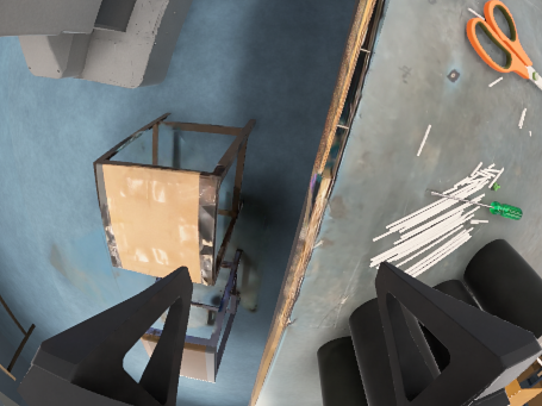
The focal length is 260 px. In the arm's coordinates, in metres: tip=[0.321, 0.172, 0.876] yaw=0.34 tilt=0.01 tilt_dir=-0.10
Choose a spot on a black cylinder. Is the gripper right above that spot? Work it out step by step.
Black cylinder: at (506, 297)
Going straight down, the gripper lands at: (279, 101)
Offset right in the picture ≈ 0.276 m
Offset up in the picture ≈ -0.114 m
Picture right, in the arm's axes = (cos(yaw), sin(yaw)) = (cos(0.34), sin(0.34)) = (0.943, 0.333)
Picture up, in the arm's axes = (-sin(yaw), cos(yaw)) = (-0.333, 0.943)
Move = offset right × picture right + offset up × picture up = 0.276 × (0.943, 0.333) + (-0.114) × (-0.333, 0.943) = (0.298, -0.016) m
Target = tip + move = (0.321, 0.172) + (0.298, -0.016) = (0.619, 0.156) m
Distance to move = √(0.298² + (-0.016)²) = 0.298 m
Lined up (within 0.02 m)? 0.298 ≥ 0.02, so no
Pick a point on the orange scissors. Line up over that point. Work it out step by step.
Orange scissors: at (514, 62)
Going straight down, the gripper lands at: (279, 101)
Offset right in the picture ≈ 0.240 m
Offset up in the picture ≈ 0.145 m
Picture right, in the arm's axes = (cos(yaw), sin(yaw)) = (cos(0.34), sin(0.34)) = (0.943, 0.333)
Picture up, in the arm's axes = (-sin(yaw), cos(yaw)) = (-0.333, 0.943)
Move = offset right × picture right + offset up × picture up = 0.240 × (0.943, 0.333) + 0.145 × (-0.333, 0.943) = (0.178, 0.217) m
Target = tip + move = (0.321, 0.172) + (0.178, 0.217) = (0.499, 0.389) m
Distance to move = √(0.178² + 0.217²) = 0.281 m
Already lined up (within 0.02 m)? 0.281 ≥ 0.02, so no
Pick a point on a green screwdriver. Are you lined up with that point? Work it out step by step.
Green screwdriver: at (516, 211)
Going straight down, the gripper lands at: (279, 101)
Offset right in the picture ≈ 0.310 m
Offset up in the picture ≈ -0.032 m
Picture right, in the arm's axes = (cos(yaw), sin(yaw)) = (cos(0.34), sin(0.34)) = (0.943, 0.333)
Picture up, in the arm's axes = (-sin(yaw), cos(yaw)) = (-0.333, 0.943)
Move = offset right × picture right + offset up × picture up = 0.310 × (0.943, 0.333) + (-0.032) × (-0.333, 0.943) = (0.303, 0.073) m
Target = tip + move = (0.321, 0.172) + (0.303, 0.073) = (0.624, 0.245) m
Distance to move = √(0.303² + 0.073²) = 0.312 m
Lined up (within 0.02 m)? 0.312 ≥ 0.02, so no
